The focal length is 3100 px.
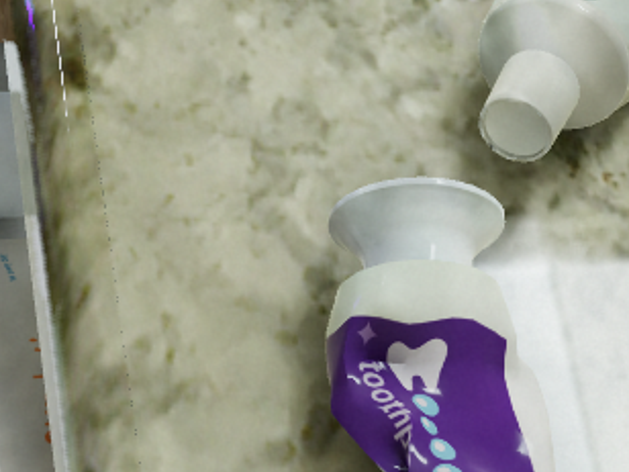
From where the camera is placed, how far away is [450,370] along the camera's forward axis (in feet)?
2.086

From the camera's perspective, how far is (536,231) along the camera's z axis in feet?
2.272

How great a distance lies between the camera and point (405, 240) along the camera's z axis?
0.646 m

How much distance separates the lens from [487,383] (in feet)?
2.100

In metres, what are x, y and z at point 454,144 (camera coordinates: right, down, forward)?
(0.032, -0.021, 0.704)

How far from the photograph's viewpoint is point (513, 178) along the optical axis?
2.298ft

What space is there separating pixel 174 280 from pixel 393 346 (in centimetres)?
5.8

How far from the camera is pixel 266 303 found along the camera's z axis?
2.193 feet

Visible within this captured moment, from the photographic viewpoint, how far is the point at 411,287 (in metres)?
0.635

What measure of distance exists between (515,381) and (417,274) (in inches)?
1.29

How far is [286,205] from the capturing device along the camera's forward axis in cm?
68.5

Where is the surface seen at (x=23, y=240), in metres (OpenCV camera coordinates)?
(-0.077, 0.001, 0.816)

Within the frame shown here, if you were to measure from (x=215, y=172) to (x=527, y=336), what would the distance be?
3.08 inches

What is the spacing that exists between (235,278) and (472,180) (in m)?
0.063

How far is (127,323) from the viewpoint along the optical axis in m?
0.659

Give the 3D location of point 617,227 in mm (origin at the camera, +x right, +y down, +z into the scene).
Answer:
(68, -2, 697)
